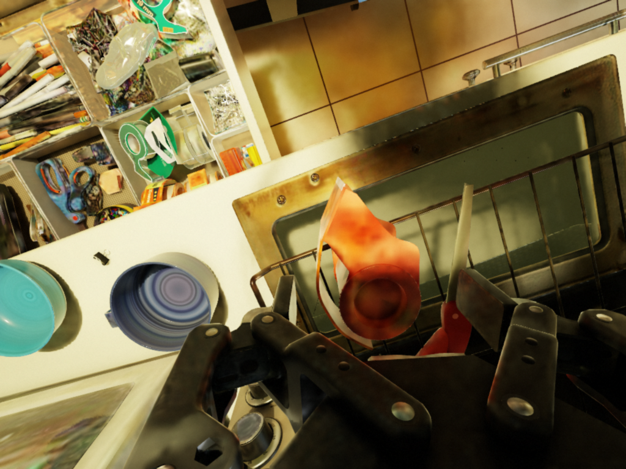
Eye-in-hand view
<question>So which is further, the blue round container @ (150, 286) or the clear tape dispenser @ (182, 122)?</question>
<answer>clear tape dispenser</answer>
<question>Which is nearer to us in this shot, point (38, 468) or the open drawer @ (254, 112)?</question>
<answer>point (38, 468)</answer>
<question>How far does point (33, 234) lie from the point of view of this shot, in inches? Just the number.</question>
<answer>20.6</answer>
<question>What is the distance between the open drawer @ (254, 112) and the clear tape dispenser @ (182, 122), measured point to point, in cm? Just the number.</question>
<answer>17.3</answer>
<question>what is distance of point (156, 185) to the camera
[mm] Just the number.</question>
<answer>489</answer>
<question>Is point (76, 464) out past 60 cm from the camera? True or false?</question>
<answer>false</answer>
